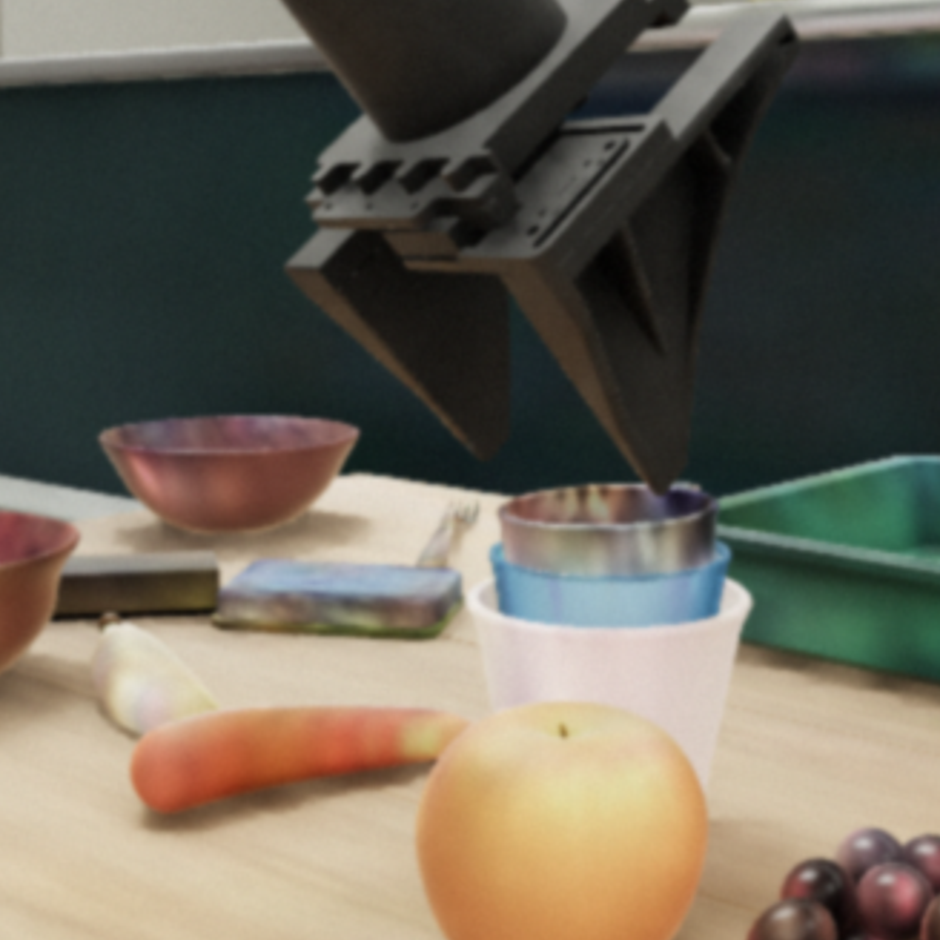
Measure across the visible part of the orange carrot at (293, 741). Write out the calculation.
Real size ≈ 11.4 cm
Edge pixels: (129, 775), (445, 710)
Size in the image = sqrt((445 - 129)^2 + (775 - 710)^2) = 323 px
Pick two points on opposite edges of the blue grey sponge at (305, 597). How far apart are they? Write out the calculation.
Real size ≈ 12.0 cm
Edge pixels: (218, 592), (463, 606)
Size in the image = sqrt((463 - 218)^2 + (606 - 592)^2) = 245 px
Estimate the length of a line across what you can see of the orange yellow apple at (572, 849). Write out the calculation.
Real size ≈ 7.5 cm
Edge pixels: (415, 849), (707, 849)
Size in the image = 707 - 415 = 292 px
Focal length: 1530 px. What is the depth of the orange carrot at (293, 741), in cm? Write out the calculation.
Distance from the camera = focal length * real size / size in the image = 1530 * 11.4 / 323 = 54.0 cm
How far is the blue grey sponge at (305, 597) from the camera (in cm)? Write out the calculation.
Distance from the camera = focal length * real size / size in the image = 1530 * 12.0 / 245 = 74.9 cm
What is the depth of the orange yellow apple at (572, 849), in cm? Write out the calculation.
Distance from the camera = focal length * real size / size in the image = 1530 * 7.5 / 292 = 39.3 cm
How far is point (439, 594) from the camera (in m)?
0.756
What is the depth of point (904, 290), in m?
1.068
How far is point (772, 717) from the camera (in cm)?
63.4
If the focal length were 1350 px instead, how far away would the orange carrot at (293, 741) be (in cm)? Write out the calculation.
Distance from the camera = focal length * real size / size in the image = 1350 * 11.4 / 323 = 47.6 cm
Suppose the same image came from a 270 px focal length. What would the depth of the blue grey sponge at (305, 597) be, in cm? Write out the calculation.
Distance from the camera = focal length * real size / size in the image = 270 * 12.0 / 245 = 13.2 cm
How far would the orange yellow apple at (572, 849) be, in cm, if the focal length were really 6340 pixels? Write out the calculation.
Distance from the camera = focal length * real size / size in the image = 6340 * 7.5 / 292 = 162.8 cm
